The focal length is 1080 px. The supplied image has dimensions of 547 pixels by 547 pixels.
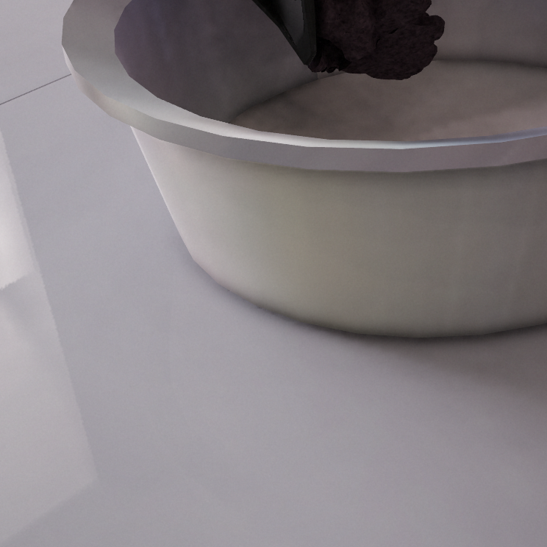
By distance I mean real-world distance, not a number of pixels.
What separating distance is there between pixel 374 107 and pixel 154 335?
24.2cm

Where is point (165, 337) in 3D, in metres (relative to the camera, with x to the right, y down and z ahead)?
(-0.053, 0.032, 0.532)

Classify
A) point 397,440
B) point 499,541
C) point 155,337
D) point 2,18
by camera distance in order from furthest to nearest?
point 2,18
point 155,337
point 397,440
point 499,541

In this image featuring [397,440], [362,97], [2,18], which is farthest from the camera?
[2,18]

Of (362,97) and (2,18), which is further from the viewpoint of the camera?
(2,18)

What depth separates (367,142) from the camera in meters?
0.432

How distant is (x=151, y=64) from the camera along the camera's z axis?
2.034 feet

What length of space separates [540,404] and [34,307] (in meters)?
0.263

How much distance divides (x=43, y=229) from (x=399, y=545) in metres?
0.315

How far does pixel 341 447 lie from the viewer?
45.5cm

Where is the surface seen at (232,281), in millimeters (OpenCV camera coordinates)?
(-21, 4, 547)

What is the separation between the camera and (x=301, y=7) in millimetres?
595

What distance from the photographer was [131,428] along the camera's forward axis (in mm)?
479

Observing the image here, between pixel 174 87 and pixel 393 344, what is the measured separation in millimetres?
230

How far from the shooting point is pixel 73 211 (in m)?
0.645

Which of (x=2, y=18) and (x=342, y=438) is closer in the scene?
(x=342, y=438)

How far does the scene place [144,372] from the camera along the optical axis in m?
0.511

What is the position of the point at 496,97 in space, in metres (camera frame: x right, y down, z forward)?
(0.141, -0.112, 0.684)

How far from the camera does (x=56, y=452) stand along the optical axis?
18.57 inches

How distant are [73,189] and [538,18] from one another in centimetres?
31.9

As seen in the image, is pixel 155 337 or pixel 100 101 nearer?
pixel 100 101

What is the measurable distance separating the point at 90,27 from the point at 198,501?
0.864 ft

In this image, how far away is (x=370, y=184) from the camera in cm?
44.4
